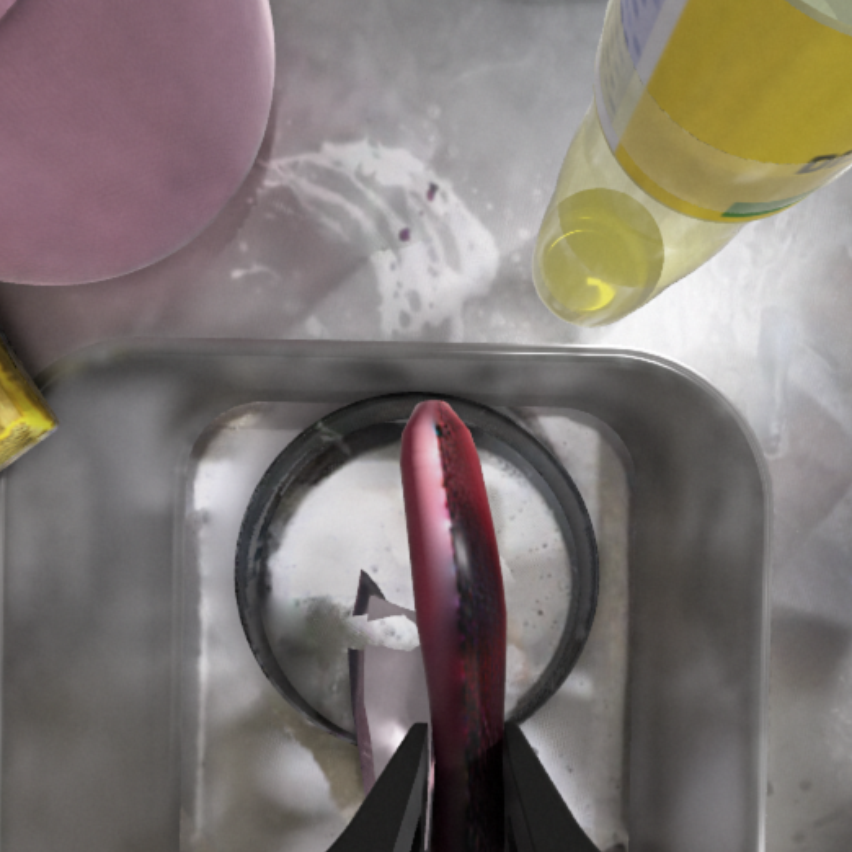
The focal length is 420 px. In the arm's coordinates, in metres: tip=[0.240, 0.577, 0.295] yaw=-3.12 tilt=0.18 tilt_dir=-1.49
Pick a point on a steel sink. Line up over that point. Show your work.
Steel sink: pixel (699, 510)
Going straight down, the gripper lands at: (471, 523)
Gap right in the picture ≈ 0.154 m
Gap up in the picture ≈ 0.022 m
Picture right, in the arm's axes = (cos(yaw), sin(yaw)) = (cos(-3.12), sin(-3.12)) = (-1.000, -0.022)
Picture up, in the arm's axes = (-sin(yaw), cos(yaw)) = (0.022, -1.000)
Move = gap right × picture right + gap up × picture up = 0.154 × (-1.000, -0.022) + 0.022 × (0.022, -1.000) = (-0.154, -0.025) m
Goal = tip + move = (0.240, 0.577) + (-0.154, -0.025) = (0.086, 0.552) m
Distance to move = √((-0.154)² + (-0.025)²) = 0.156 m
Lined up before the move (within 0.02 m)? 0.156 ≥ 0.02, so no
